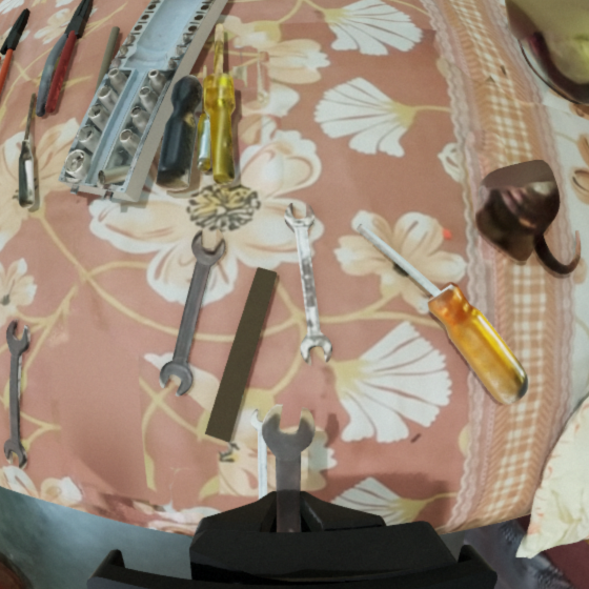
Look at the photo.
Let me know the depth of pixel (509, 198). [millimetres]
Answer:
198
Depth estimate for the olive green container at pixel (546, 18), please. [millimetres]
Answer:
184
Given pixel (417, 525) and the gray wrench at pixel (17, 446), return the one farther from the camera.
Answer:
gray wrench at pixel (17, 446)
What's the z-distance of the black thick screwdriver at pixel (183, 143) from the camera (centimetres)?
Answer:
19.8
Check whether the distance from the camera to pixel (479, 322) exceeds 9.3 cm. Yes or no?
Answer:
yes
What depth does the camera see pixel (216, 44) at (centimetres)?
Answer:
21.1
